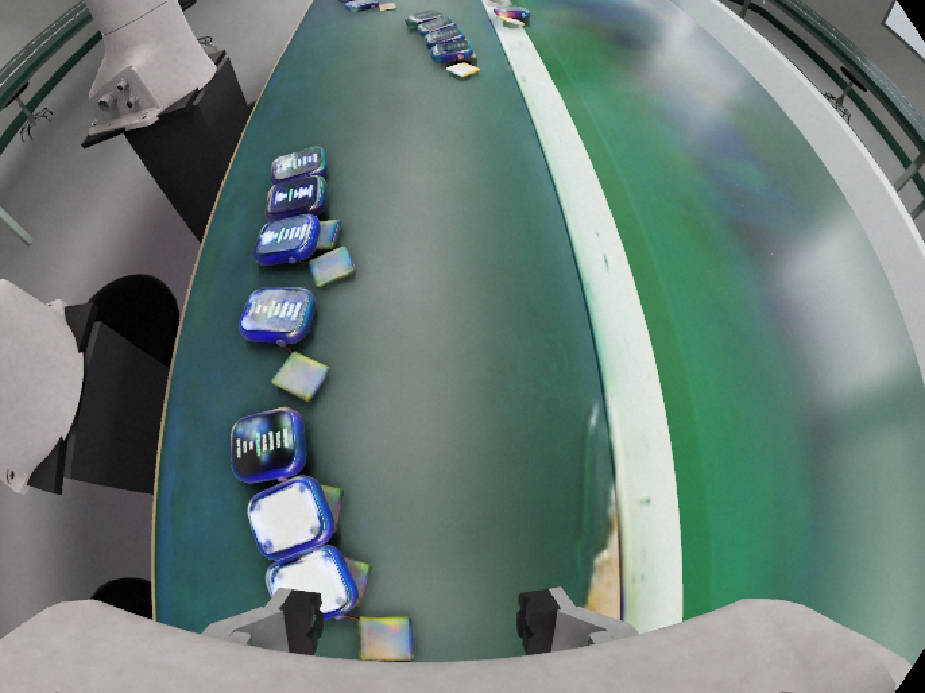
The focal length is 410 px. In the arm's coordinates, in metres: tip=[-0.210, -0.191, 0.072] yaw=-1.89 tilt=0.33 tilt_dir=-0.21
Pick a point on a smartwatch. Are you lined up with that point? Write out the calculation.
Smartwatch: pixel (310, 576)
Going straight down, the gripper lands at: (426, 572)
Gap right in the picture ≈ -0.062 m
Gap up in the picture ≈ -0.003 m
Picture right, in the arm's axes = (cos(yaw), sin(yaw)) = (cos(-1.89), sin(-1.89)) = (-0.314, -0.949)
Picture up, in the arm's axes = (-sin(yaw), cos(yaw)) = (0.949, -0.314)
Move = gap right × picture right + gap up × picture up = -0.062 × (-0.314, -0.949) + (-0.003) × (0.949, -0.314) = (0.017, 0.060) m
New position = tip + move = (-0.210, -0.191) + (0.017, 0.060) = (-0.193, -0.131) m
Distance to move = √(0.017² + 0.060²) = 0.062 m
Lined up (within 0.02 m)? 0.062 ≥ 0.02, so no
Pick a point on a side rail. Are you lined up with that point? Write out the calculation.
Side rail: pixel (660, 541)
Going straight down, the gripper lands at: (426, 572)
Gap right in the picture ≈ 0.143 m
Gap up in the picture ≈ 0.004 m
Picture right, in the arm's axes = (cos(yaw), sin(yaw)) = (cos(-1.89), sin(-1.89)) = (-0.314, -0.949)
Picture up, in the arm's axes = (-sin(yaw), cos(yaw)) = (0.949, -0.314)
Move = gap right × picture right + gap up × picture up = 0.143 × (-0.314, -0.949) + 0.004 × (0.949, -0.314) = (-0.041, -0.137) m
New position = tip + move = (-0.210, -0.191) + (-0.041, -0.137) = (-0.251, -0.328) m
Distance to move = √((-0.041)² + (-0.137)²) = 0.143 m
Lined up (within 0.02 m)? 0.143 ≥ 0.02, so no
